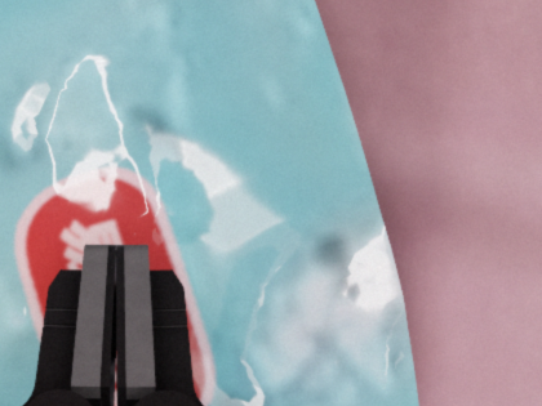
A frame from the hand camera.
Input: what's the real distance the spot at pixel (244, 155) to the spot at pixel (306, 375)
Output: approximately 5.7 centimetres
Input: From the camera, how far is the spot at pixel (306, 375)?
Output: approximately 14.9 centimetres
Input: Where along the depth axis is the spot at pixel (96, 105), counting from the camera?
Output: approximately 13.6 centimetres
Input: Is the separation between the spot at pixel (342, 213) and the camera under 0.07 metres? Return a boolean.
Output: false
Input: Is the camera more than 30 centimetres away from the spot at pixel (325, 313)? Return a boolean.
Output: false
